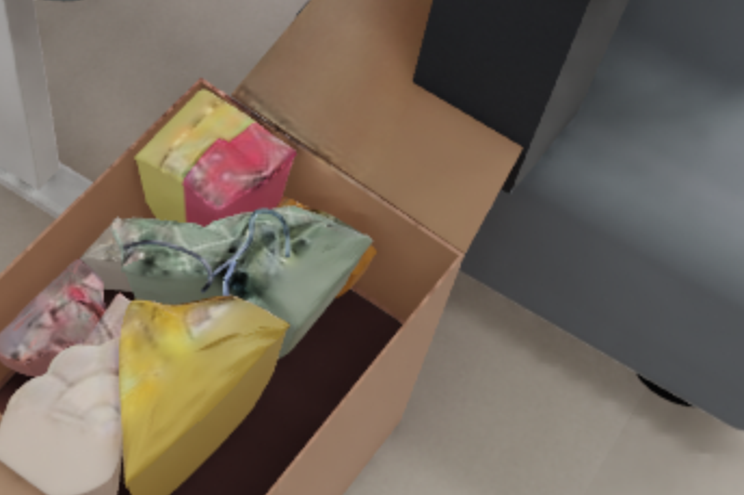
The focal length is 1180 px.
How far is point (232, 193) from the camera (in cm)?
120.9
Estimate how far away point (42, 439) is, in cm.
105.8
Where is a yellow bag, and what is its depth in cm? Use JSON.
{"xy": [174, 416], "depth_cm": 105.3}
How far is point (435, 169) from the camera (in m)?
1.204
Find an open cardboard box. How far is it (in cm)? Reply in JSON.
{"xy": [355, 124], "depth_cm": 123.2}
